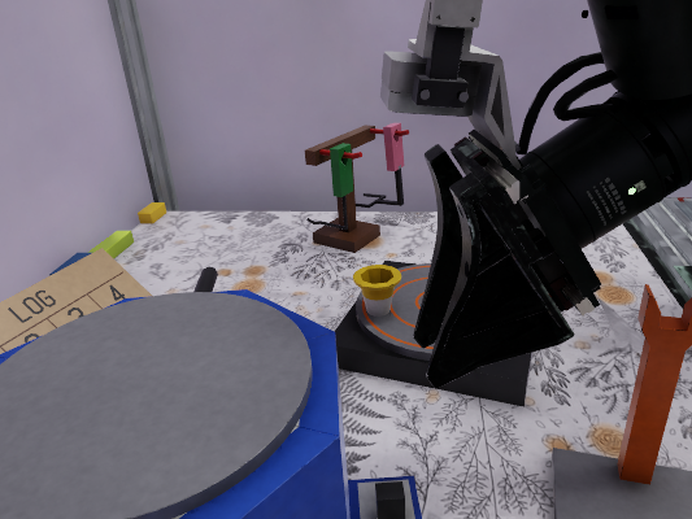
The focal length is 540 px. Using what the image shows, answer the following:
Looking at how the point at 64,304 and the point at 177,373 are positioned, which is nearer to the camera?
the point at 177,373

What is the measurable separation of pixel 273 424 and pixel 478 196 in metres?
0.130

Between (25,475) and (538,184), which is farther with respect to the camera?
(538,184)

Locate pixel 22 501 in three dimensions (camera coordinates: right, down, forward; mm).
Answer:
(-116, 87, 193)

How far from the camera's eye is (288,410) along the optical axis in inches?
8.96

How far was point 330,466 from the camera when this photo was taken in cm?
22.3

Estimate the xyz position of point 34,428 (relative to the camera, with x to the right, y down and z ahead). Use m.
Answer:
(-0.132, 0.072, 0.226)

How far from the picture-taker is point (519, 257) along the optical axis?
25.4 cm

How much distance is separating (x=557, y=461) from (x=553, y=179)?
0.221 metres

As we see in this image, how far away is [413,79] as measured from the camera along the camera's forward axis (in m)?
0.247

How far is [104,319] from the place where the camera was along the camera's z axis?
0.992 feet

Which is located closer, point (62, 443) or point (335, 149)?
point (62, 443)

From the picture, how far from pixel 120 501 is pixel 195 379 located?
0.067m

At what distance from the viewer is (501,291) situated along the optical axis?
284mm

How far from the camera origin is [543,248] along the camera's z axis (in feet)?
0.883

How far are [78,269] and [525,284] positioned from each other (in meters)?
0.440

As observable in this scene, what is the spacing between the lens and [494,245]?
10.25 inches
